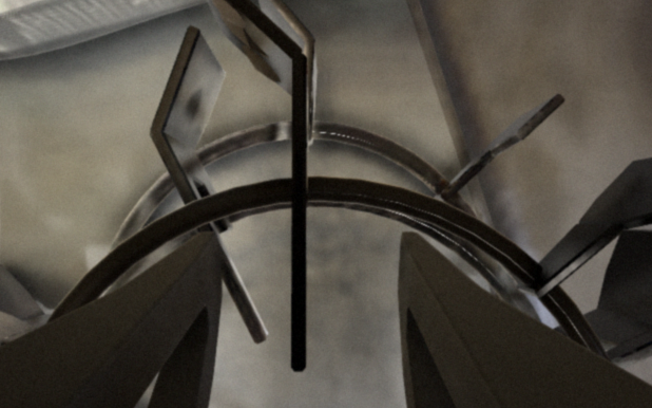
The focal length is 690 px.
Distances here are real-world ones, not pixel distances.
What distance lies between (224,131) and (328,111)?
1.58 inches

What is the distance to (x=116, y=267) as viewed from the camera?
0.518 feet

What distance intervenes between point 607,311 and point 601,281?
0.170 metres

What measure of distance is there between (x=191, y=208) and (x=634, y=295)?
0.123 meters

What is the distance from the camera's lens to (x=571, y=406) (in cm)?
6.2

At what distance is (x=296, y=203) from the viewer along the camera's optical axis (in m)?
0.121

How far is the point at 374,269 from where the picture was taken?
10.15 inches

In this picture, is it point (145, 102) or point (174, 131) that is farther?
point (145, 102)

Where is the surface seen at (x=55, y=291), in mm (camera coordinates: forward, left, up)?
(259, 101, -32)

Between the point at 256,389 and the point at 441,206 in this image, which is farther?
the point at 256,389

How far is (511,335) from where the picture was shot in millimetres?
78

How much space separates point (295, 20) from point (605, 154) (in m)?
0.221

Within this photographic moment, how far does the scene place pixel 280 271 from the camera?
0.848ft

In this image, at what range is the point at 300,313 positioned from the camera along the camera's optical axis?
4.75 inches

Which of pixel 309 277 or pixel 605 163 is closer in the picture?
pixel 309 277

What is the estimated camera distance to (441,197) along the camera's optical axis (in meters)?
0.241

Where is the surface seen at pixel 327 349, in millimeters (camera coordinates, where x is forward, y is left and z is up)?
(257, -1, -54)
